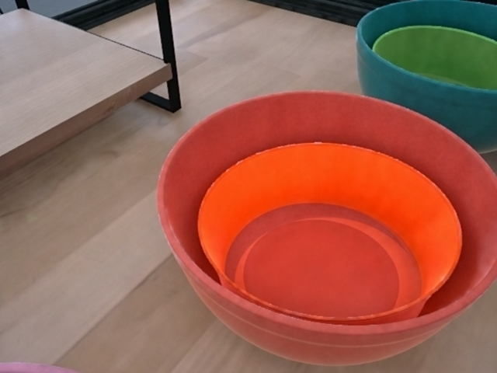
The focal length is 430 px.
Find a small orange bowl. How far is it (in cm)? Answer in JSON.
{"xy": [284, 259], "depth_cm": 23.2}
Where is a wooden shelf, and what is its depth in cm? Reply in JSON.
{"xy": [74, 89], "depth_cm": 29.7}
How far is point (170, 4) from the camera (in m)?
0.544
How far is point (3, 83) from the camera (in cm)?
30.5
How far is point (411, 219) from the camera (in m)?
0.223
